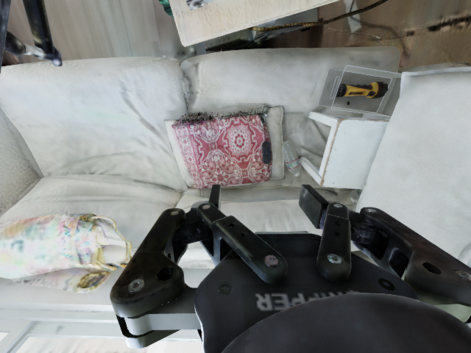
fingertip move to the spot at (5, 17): left: 312 mm, then up: 183 mm, then forward: 149 mm
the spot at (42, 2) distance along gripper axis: 215 mm
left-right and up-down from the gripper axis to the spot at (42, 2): left: 311 mm, then up: 225 mm
